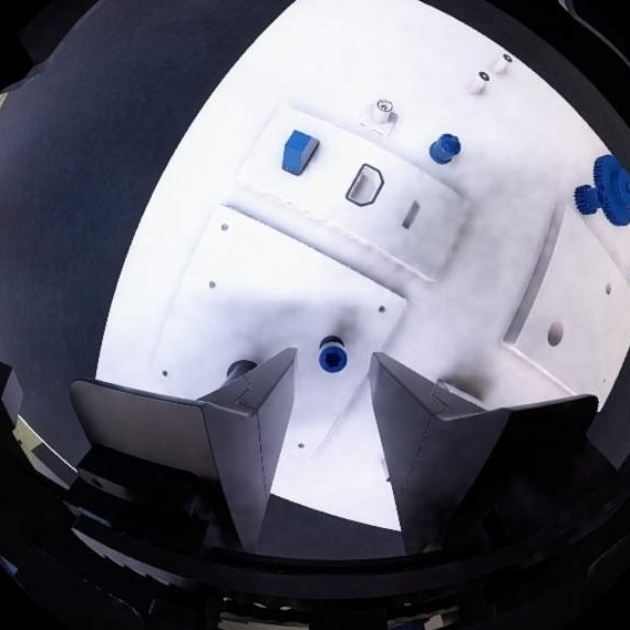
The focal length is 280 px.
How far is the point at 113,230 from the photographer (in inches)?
5.84

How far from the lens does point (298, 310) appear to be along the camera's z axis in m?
0.14

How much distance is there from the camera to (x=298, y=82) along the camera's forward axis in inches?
4.92

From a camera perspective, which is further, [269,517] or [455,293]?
[269,517]

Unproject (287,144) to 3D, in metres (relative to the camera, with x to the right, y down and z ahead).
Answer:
(-0.013, -0.077, 0.110)

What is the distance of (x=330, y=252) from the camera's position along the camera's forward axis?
0.14 m

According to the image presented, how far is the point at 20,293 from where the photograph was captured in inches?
6.21

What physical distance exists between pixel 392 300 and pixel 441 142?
0.292 feet

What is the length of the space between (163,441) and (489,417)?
0.168 feet

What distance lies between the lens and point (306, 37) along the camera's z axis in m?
0.12

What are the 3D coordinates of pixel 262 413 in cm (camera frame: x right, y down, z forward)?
(-1.2, 2.2, 6.0)

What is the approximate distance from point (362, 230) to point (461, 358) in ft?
0.31

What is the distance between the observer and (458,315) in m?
0.15

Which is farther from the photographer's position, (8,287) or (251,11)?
(8,287)

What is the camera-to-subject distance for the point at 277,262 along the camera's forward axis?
0.14 metres

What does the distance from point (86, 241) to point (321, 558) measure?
0.33 m

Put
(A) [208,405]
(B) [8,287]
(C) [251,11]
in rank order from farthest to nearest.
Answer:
1. (B) [8,287]
2. (C) [251,11]
3. (A) [208,405]
